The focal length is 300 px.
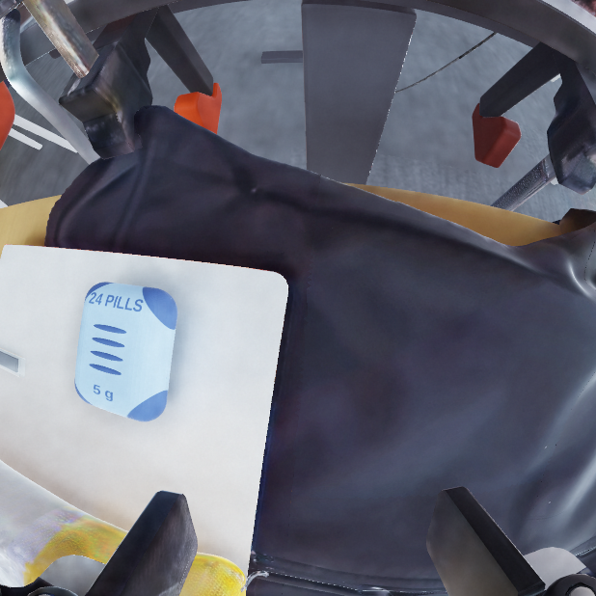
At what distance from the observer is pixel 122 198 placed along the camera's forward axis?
13.2cm

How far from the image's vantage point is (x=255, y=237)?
4.89 inches

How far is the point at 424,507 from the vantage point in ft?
0.334

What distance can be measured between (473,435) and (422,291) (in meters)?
0.063

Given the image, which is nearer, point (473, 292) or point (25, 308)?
point (473, 292)

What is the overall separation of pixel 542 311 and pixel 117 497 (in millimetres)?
196

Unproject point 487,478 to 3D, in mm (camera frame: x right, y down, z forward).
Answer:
(85, 81, 99)

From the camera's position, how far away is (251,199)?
4.97 inches

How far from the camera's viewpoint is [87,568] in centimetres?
2.8

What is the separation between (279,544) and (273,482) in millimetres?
33

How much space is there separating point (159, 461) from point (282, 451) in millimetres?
53

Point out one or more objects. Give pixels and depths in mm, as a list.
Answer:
- light blue box [131, 331]: 94 mm

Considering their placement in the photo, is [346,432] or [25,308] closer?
[346,432]

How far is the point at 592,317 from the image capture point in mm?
74

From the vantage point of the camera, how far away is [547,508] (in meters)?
0.090

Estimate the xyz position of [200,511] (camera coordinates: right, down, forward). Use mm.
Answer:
(-42, 90, 100)

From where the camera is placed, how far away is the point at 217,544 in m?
0.097
